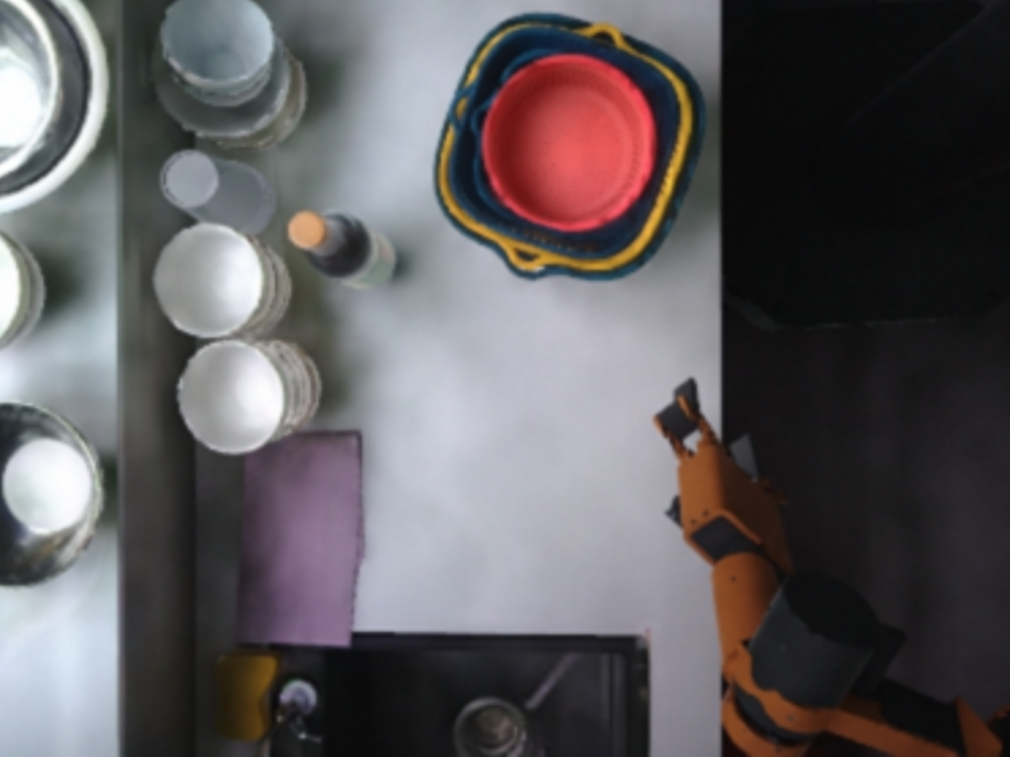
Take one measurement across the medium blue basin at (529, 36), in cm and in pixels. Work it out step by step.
Real size ≈ 23.1 cm
Edges: (449, 104), (666, 176)
Apparent size = √((666 − 449)² + (176 − 104)²) = 229 px
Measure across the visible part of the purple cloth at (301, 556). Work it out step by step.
Real size ≈ 24.8 cm
Edges: (296, 645), (309, 430)
Apparent size = √((309 − 296)² + (645 − 430)²) = 215 px
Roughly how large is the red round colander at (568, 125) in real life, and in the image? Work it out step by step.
Real size ≈ 17.4 cm
Edges: (568, 54), (568, 231)
Apparent size = 231 − 54 = 177 px
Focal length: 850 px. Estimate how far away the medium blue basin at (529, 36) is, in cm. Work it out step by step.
Distance from the camera = focal length × real size / apparent size = 850 × 23.1 / 229 = 85.7 cm
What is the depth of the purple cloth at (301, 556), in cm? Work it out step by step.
Distance from the camera = focal length × real size / apparent size = 850 × 24.8 / 215 = 98.0 cm
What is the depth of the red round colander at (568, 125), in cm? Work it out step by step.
Distance from the camera = focal length × real size / apparent size = 850 × 17.4 / 177 = 83.6 cm
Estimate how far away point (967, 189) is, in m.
1.240
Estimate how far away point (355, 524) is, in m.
0.970
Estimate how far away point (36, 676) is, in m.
0.808
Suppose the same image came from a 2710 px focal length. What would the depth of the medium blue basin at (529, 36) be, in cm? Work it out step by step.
Distance from the camera = focal length × real size / apparent size = 2710 × 23.1 / 229 = 273.4 cm
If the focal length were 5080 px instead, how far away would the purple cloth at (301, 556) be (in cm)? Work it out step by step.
Distance from the camera = focal length × real size / apparent size = 5080 × 24.8 / 215 = 586.0 cm
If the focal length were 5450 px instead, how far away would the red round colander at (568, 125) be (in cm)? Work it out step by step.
Distance from the camera = focal length × real size / apparent size = 5450 × 17.4 / 177 = 535.8 cm
